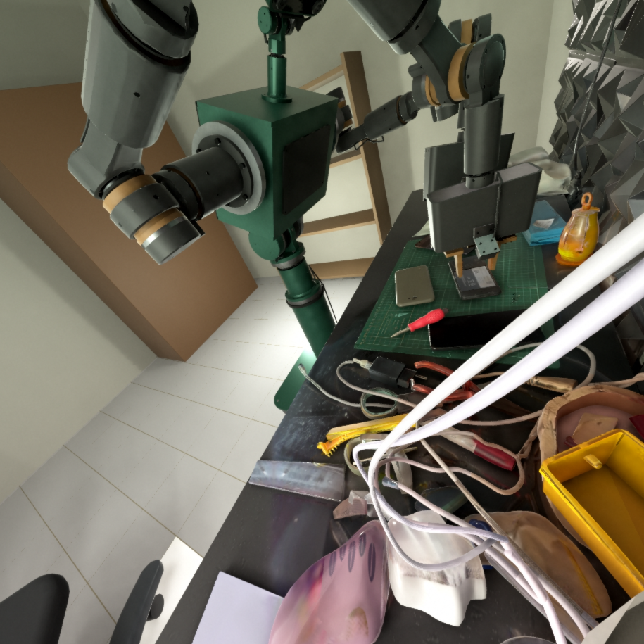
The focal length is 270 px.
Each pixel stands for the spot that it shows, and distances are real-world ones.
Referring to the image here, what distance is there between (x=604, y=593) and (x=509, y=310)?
35.2cm

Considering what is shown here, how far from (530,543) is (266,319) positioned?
7.199ft

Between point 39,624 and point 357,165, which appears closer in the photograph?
point 39,624

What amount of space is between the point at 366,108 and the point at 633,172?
62.36 inches

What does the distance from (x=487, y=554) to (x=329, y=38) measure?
2.20 m

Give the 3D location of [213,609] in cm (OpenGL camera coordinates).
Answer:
(-11.5, -30.1, -26.7)

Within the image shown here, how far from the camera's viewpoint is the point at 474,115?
343 millimetres

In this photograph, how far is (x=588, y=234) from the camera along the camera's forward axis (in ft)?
1.52

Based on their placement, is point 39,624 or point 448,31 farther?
point 39,624

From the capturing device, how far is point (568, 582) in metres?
0.20

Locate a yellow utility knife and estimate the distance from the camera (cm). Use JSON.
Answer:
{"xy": [338, 435], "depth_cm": 36.7}

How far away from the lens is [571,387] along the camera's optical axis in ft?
1.00

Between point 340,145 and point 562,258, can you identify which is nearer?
point 562,258

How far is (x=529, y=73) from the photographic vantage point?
4.376ft

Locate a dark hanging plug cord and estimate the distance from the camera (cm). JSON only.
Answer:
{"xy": [616, 12], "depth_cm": 42.2}

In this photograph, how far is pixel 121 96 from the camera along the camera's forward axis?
0.836ft

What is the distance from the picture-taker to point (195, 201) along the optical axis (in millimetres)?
445

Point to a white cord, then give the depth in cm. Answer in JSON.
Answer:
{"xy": [628, 285], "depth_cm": 2.5}

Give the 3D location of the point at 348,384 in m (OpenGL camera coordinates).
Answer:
(0.039, -0.101, -0.418)

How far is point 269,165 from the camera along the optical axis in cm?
53.8

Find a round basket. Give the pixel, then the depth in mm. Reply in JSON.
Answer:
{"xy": [547, 426], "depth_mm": 266}

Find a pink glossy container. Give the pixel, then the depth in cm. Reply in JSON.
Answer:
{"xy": [357, 590], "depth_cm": 20.9}
